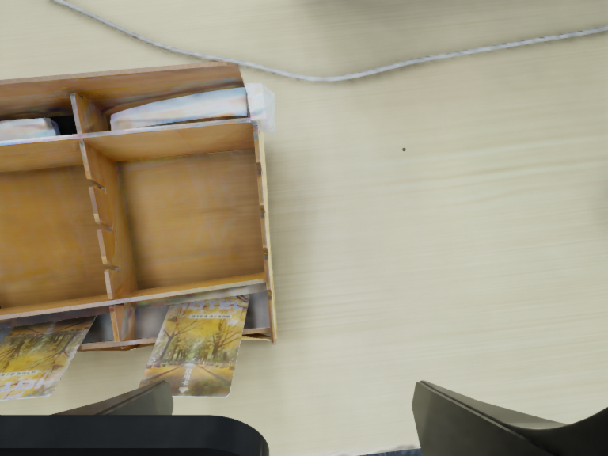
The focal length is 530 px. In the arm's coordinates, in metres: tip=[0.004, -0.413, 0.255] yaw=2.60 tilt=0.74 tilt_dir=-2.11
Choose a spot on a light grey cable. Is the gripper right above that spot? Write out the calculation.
Light grey cable: at (461, 53)
Spot straight below the gripper: (296, 342)
Error right in the picture ≈ 0.136 m
Error up in the picture ≈ 0.234 m
Picture right, in the arm's axes = (cos(yaw), sin(yaw)) = (cos(2.60), sin(2.60)) = (-0.857, 0.516)
Picture up, in the arm's axes = (-sin(yaw), cos(yaw)) = (-0.516, -0.857)
Move = error right × picture right + error up × picture up = 0.136 × (-0.857, 0.516) + 0.234 × (-0.516, -0.857) = (-0.237, -0.130) m
Target = tip + move = (0.004, -0.413) + (-0.237, -0.130) = (-0.233, -0.543) m
Length of the move = √((-0.237)² + (-0.130)²) = 0.270 m
Lined up (within 0.02 m)? 0.270 ≥ 0.02, so no
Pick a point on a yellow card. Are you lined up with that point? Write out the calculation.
Yellow card: at (184, 362)
Spot straight below the gripper: (296, 342)
Error right in the picture ≈ -0.067 m
Error up in the picture ≈ -0.007 m
Picture right, in the arm's axes = (cos(yaw), sin(yaw)) = (cos(2.60), sin(2.60)) = (-0.857, 0.516)
Picture up, in the arm's axes = (-sin(yaw), cos(yaw)) = (-0.516, -0.857)
Move = error right × picture right + error up × picture up = -0.067 × (-0.857, 0.516) + (-0.007) × (-0.516, -0.857) = (0.061, -0.029) m
Target = tip + move = (0.004, -0.413) + (0.061, -0.029) = (0.065, -0.442) m
Length of the move = √(0.061² + (-0.029)²) = 0.068 m
Lined up (within 0.02 m)? 0.068 ≥ 0.02, so no
